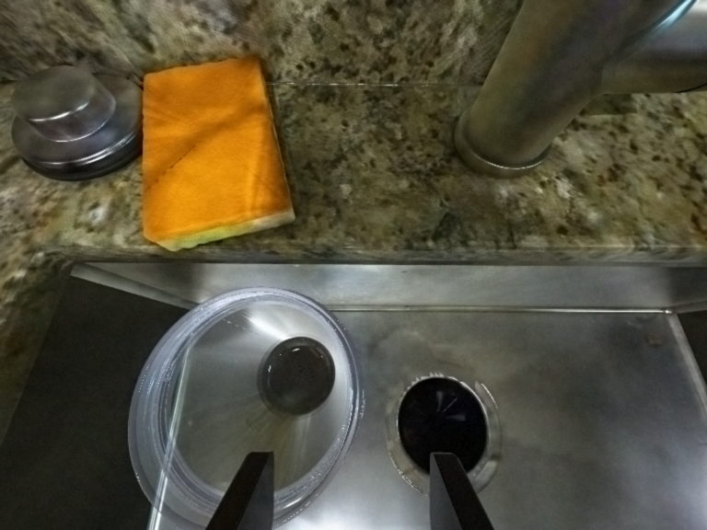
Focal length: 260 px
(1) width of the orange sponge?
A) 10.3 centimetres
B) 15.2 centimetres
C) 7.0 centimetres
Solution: C) 7.0 centimetres
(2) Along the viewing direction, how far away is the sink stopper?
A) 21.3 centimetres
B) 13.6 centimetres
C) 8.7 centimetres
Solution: B) 13.6 centimetres
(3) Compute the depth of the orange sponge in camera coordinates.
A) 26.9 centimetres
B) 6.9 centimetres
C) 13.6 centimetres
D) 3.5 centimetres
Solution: C) 13.6 centimetres
